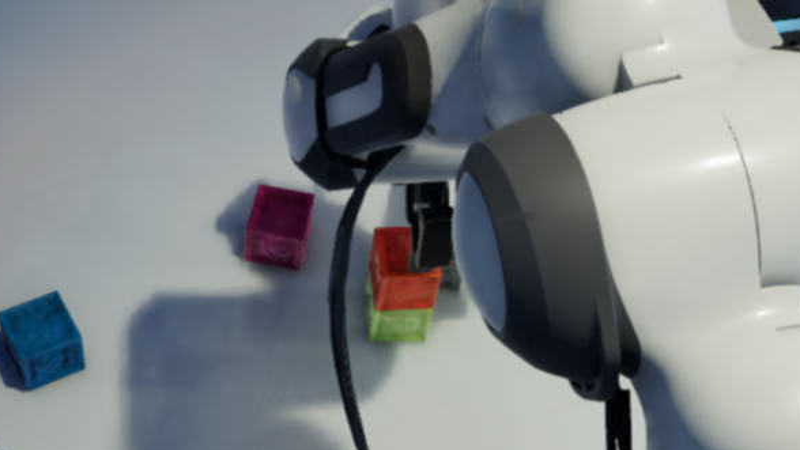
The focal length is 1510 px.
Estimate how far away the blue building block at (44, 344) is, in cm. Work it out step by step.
Physical size ≈ 7.5 cm
Edges: (26, 301), (58, 379)
Size in pixels = √((58 − 26)² + (379 − 301)²) = 84 px
Depth = focal length × physical size ÷ size in pixels = 1510 × 7.5 ÷ 84 = 134.8 cm
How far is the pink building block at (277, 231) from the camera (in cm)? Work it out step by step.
Physical size ≈ 7.4 cm
Edges: (271, 266), (285, 189)
Size in pixels = √((285 − 271)² + (266 − 189)²) = 78 px
Depth = focal length × physical size ÷ size in pixels = 1510 × 7.4 ÷ 78 = 143.3 cm
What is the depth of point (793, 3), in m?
2.70
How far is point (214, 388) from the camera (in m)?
1.34
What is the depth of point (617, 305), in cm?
59.5
